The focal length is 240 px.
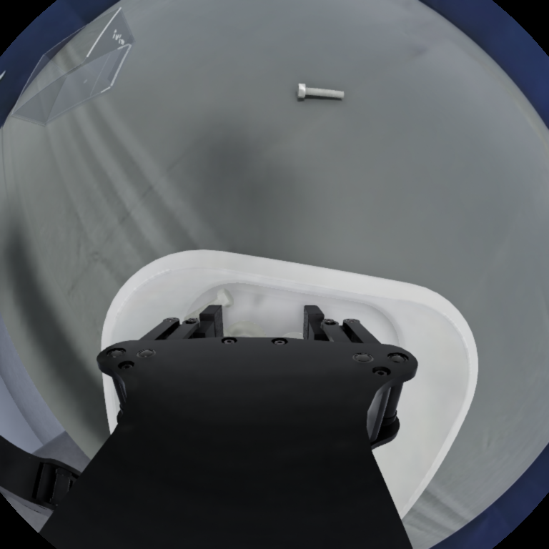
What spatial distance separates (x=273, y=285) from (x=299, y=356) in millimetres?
72

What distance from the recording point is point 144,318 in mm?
99

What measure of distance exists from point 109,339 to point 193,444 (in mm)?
72

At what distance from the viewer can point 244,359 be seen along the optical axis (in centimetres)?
6.0

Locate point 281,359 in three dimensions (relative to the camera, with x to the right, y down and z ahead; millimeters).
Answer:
(2, 22, 61)

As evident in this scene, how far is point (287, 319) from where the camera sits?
0.137 m

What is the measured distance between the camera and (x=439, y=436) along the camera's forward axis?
76 mm

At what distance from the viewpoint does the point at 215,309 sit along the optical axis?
0.390ft

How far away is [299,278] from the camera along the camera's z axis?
74 millimetres

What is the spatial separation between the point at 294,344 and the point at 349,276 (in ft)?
0.089

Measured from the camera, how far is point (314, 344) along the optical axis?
69mm

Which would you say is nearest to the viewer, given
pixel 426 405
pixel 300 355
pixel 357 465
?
pixel 357 465

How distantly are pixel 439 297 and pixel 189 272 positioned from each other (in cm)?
9.2

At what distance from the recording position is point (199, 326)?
98 millimetres

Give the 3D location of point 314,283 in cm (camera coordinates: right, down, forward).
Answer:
(1.2, 0.3, 7.4)

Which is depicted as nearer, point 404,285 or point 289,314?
point 404,285

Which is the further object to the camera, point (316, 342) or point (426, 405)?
point (426, 405)
